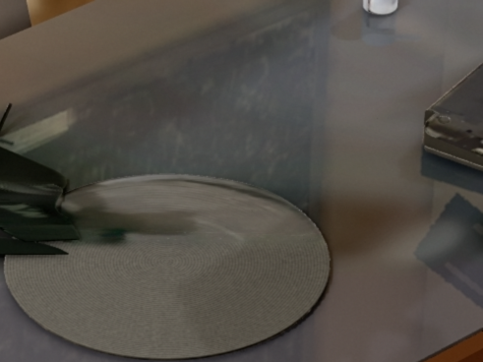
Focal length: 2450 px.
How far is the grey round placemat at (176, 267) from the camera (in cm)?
288.7
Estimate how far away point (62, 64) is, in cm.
326.0
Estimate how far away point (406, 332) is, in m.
2.778
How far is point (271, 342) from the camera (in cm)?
276.8
